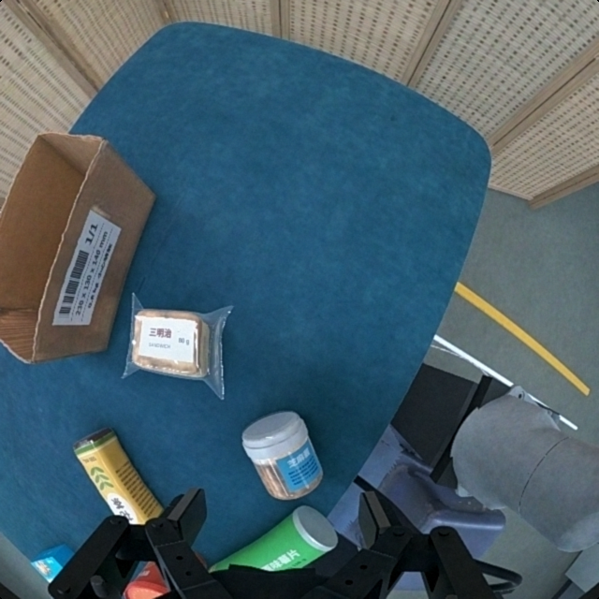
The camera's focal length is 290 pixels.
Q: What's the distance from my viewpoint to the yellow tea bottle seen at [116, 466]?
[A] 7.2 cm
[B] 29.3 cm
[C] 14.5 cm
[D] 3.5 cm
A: B
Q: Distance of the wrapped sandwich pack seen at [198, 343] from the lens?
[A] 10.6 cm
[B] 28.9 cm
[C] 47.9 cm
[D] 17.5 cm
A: B
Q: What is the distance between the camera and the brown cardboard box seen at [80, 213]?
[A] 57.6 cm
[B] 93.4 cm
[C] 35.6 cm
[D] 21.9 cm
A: D
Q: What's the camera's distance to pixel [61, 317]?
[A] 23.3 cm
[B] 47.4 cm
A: A
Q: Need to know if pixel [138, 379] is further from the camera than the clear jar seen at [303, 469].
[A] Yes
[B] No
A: A
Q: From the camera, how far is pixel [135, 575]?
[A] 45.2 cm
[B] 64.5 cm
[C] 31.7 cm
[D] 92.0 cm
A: C
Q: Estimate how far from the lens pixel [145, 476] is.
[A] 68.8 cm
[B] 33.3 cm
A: B
